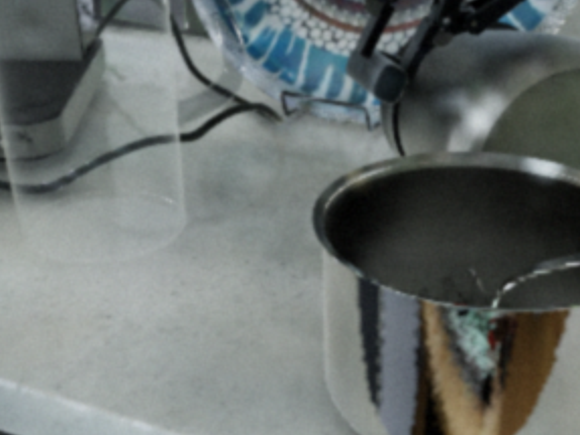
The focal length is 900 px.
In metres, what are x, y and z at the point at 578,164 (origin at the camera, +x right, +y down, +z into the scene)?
(0.182, -0.034, 0.555)

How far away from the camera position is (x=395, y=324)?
0.39 meters

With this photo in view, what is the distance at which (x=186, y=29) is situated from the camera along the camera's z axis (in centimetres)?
111.7

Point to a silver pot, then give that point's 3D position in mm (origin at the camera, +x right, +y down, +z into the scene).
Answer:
[550,332], at (110, 48, 368)

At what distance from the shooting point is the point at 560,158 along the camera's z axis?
55.0 cm

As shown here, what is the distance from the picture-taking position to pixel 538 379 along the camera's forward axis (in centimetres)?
37.9

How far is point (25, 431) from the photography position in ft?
1.68

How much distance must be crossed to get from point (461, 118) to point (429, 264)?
0.09m

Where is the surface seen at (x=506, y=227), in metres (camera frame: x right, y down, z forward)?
(0.127, 0.006, 0.518)

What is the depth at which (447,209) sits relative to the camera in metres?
0.52

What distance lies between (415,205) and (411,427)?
5.95 inches

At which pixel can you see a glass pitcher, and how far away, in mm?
(61, 61), 552 mm

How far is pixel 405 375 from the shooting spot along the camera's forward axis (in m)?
0.40

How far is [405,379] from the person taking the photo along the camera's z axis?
396 millimetres
